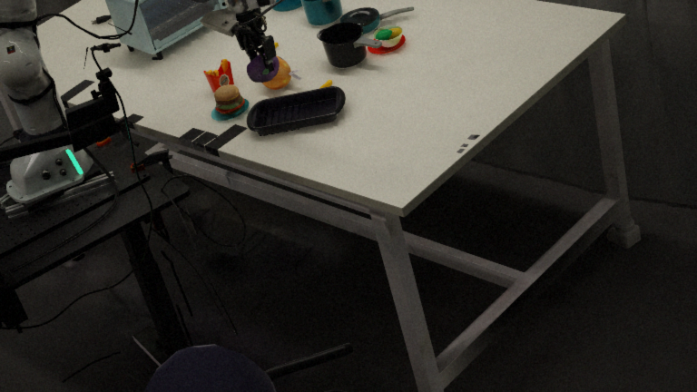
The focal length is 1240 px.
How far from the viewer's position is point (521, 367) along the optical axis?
3.35 m

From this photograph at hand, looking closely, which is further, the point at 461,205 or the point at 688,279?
the point at 461,205

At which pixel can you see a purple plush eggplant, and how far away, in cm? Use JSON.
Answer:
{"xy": [256, 71], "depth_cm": 307.4}

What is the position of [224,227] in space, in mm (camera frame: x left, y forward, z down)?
(427, 4258, 108)

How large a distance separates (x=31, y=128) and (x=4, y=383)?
1172 millimetres

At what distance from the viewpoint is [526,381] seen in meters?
3.30

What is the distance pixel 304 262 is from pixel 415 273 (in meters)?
0.39

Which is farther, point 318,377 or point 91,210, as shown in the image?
point 318,377

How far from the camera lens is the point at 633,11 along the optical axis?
11.405 ft

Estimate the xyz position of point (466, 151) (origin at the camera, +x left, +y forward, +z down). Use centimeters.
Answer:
(-27.1, 283.0, -10.1)

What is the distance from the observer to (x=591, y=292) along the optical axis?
353.3 centimetres

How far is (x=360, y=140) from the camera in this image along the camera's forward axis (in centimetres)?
298.2

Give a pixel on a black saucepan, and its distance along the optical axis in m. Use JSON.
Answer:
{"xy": [338, 35], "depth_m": 3.358}

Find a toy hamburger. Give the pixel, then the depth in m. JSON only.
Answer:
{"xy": [232, 101], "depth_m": 3.208}

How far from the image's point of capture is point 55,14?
294.2 centimetres

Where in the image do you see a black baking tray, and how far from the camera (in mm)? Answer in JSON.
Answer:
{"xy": [291, 112], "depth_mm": 3167}

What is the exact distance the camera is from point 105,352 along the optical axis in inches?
150.84

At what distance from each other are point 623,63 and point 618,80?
6.1 cm

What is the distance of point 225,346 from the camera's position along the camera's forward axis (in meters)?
3.72

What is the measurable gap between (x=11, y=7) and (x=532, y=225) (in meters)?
1.78

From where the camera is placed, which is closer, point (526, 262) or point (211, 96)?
point (211, 96)
